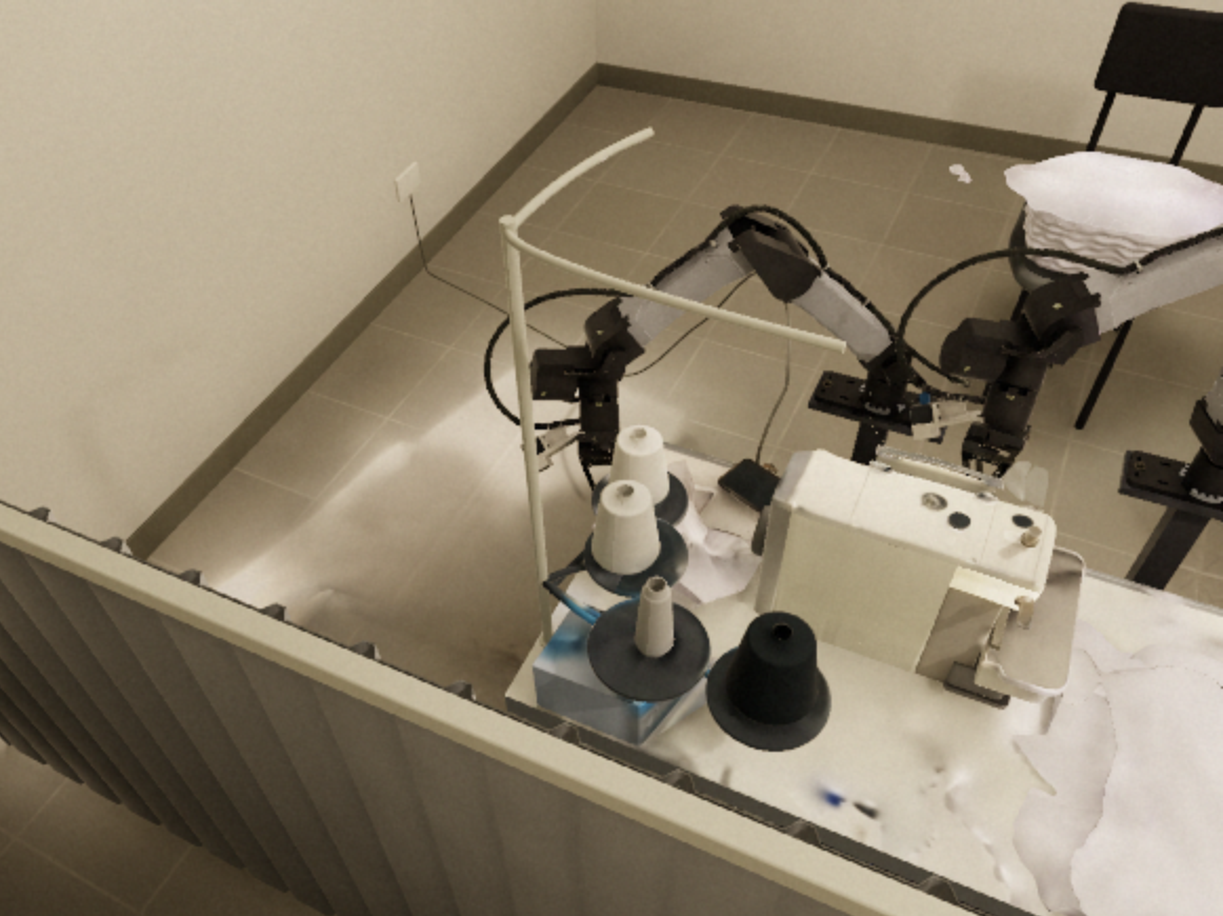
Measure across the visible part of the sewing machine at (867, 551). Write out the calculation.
True span: about 29.9 cm
Edges: (768, 519), (1033, 604)
Span in pixels = sqrt((1033 - 768)^2 + (604 - 519)^2) = 278 px
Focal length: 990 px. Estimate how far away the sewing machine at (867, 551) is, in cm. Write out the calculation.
Distance = focal length * true span / span in pixels = 990 * 29.9 / 278 = 106.5 cm
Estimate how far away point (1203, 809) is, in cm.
110.3
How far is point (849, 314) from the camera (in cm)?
139.0
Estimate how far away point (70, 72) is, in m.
1.89
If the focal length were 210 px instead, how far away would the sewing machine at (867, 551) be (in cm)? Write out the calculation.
Distance = focal length * true span / span in pixels = 210 * 29.9 / 278 = 22.6 cm
